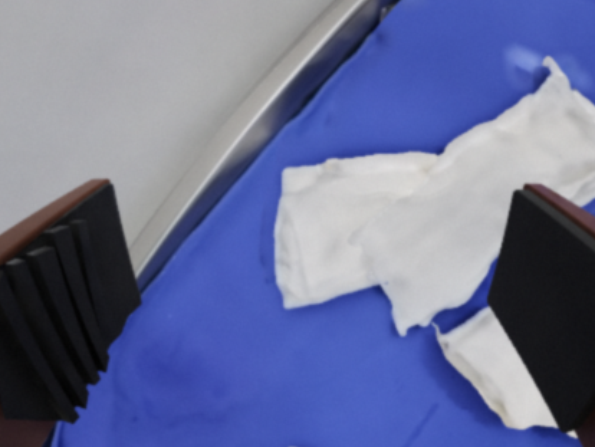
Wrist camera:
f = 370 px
The flat gauze strip seen at (554, 131) lies at roughly 22.4cm from the camera.
In this image, the depth of the spot at (122, 272) is roughly 6.4cm.
In this photo, of the spot at (387, 278) and the spot at (33, 352), the more distant one is the spot at (387, 278).
The spot at (429, 155) has a depth from the camera of 23.1cm.
The distance between the lens and the spot at (474, 276) is 21.9cm.
Between the spot at (35, 417) and the spot at (480, 337), the one lying at greater depth is the spot at (480, 337).
